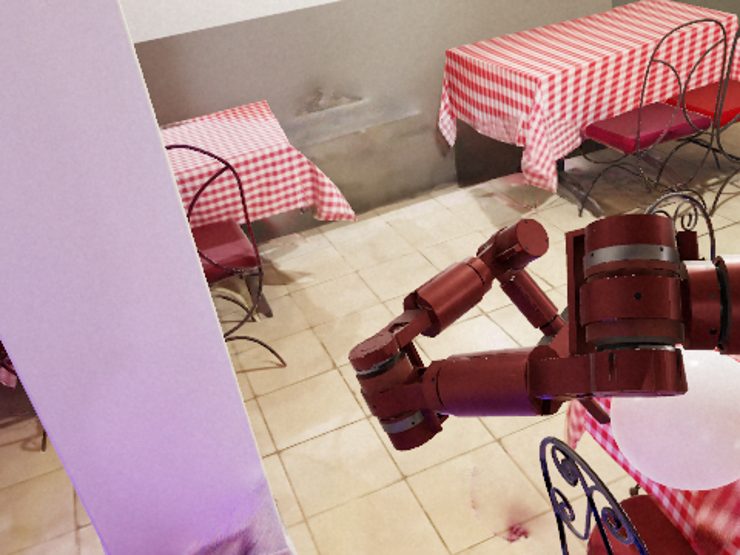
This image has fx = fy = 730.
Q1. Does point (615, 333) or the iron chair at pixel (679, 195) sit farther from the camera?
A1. iron chair at pixel (679, 195)

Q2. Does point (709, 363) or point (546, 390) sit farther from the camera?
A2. point (709, 363)

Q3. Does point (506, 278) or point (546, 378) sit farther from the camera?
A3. point (506, 278)

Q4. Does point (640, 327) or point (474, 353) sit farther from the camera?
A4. point (474, 353)

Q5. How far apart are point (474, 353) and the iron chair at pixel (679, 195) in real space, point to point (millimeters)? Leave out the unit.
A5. 1093

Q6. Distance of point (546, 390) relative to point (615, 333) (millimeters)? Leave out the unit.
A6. 103

